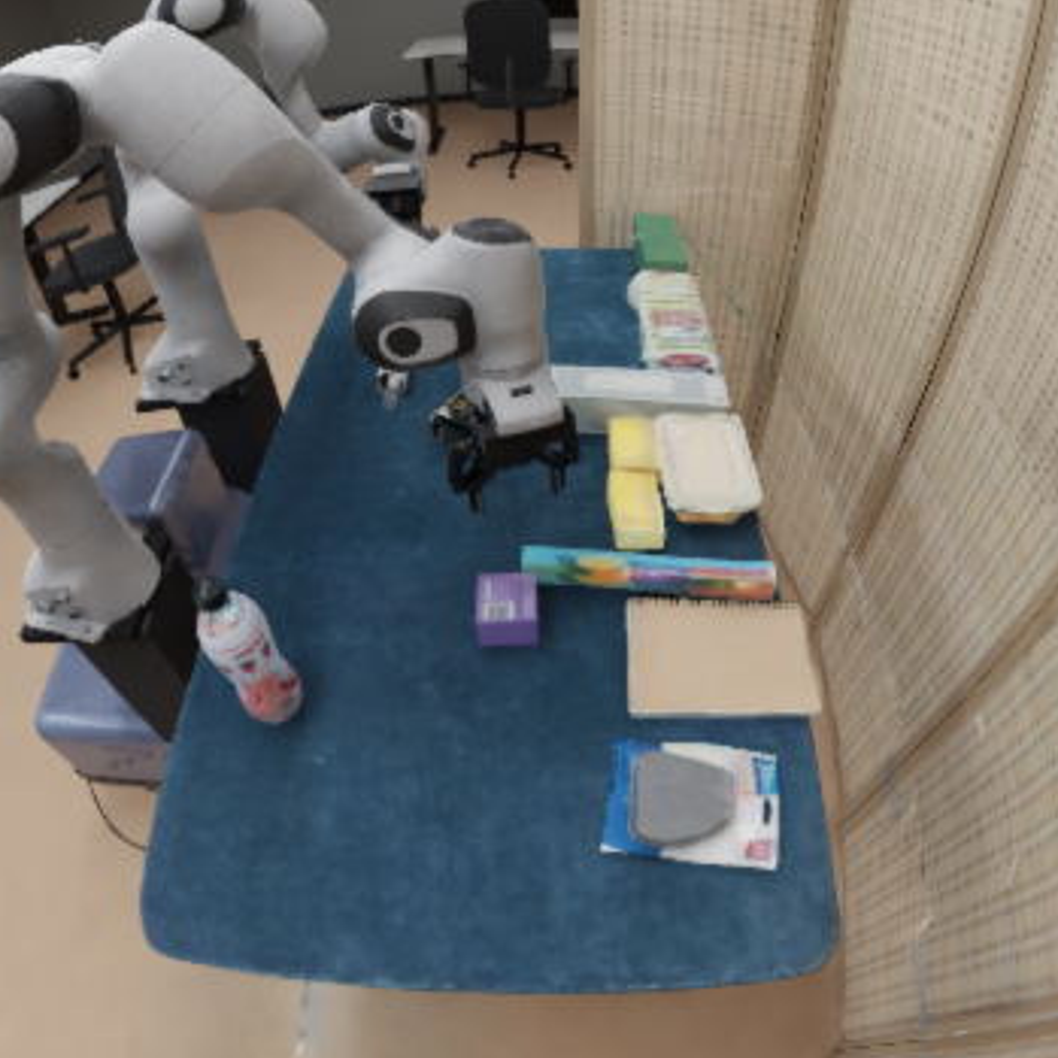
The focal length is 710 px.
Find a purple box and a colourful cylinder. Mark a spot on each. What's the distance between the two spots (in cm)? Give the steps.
Purple box: pixel (510, 607), depth ≈ 77.1 cm
Colourful cylinder: pixel (598, 568), depth ≈ 80.8 cm
Offset across the image ≈ 10.9 cm
Depth offset = 80.8 - 77.1 = 3.7 cm
Straight-line distance = √(offset across the image² + depth offset²) = √(10.9² + 3.7²) = 11.5 cm
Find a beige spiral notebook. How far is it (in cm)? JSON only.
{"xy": [756, 677], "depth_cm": 74.9}
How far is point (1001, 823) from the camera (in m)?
0.77
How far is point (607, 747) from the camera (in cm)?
72.3
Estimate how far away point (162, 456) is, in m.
1.00
